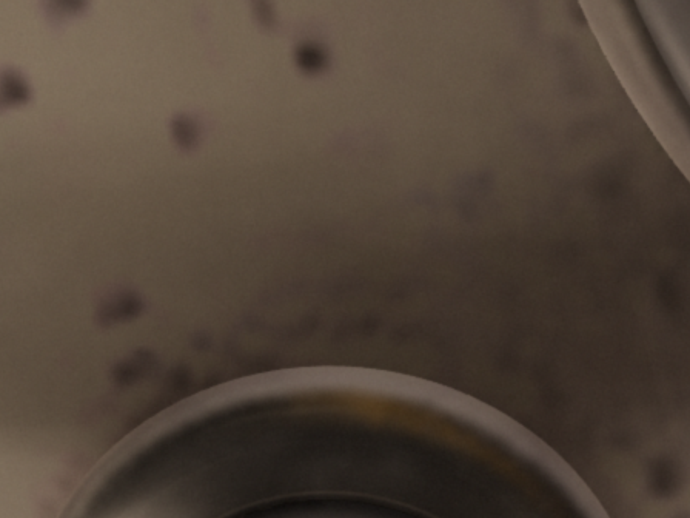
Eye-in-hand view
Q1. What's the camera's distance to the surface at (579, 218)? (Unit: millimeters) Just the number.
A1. 131

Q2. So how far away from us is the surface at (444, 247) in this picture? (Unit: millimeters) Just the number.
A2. 132

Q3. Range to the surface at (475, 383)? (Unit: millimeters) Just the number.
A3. 135

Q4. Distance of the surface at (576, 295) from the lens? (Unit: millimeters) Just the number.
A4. 133

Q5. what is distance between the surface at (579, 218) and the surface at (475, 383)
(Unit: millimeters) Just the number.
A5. 17

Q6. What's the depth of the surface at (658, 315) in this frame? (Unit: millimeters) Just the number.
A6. 133

